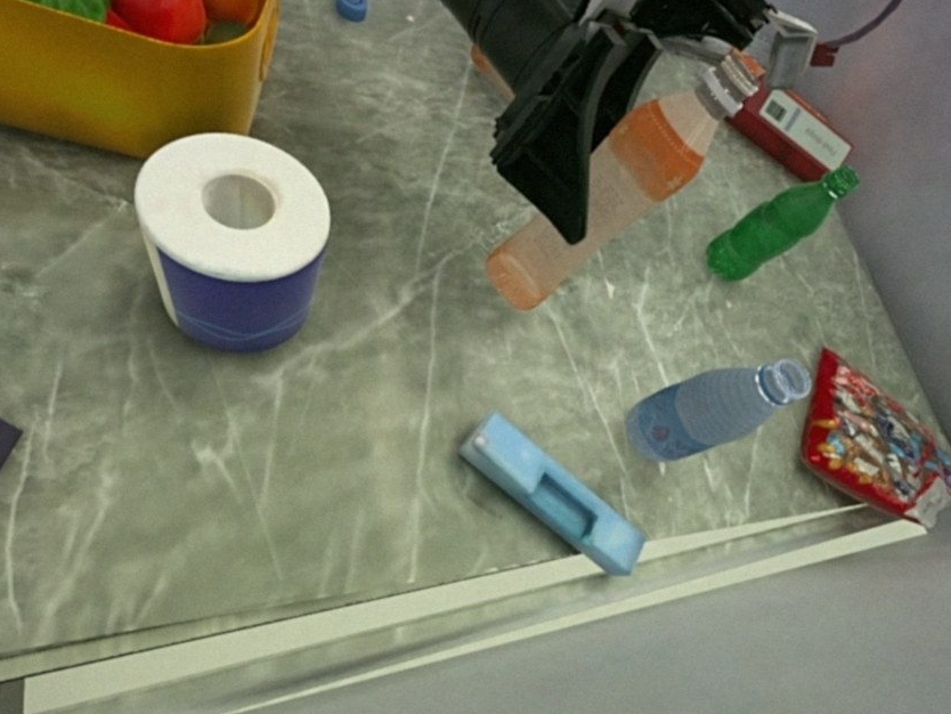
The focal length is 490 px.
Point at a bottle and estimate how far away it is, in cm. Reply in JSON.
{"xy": [525, 264], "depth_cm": 39.5}
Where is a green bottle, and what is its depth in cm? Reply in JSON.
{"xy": [795, 210], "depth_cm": 51.1}
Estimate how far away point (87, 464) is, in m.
0.314
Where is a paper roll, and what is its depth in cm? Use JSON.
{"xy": [246, 251], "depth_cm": 27.9}
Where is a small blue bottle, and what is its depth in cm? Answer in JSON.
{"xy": [736, 392], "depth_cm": 37.4}
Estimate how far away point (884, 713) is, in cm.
20.0
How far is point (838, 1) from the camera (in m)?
0.787
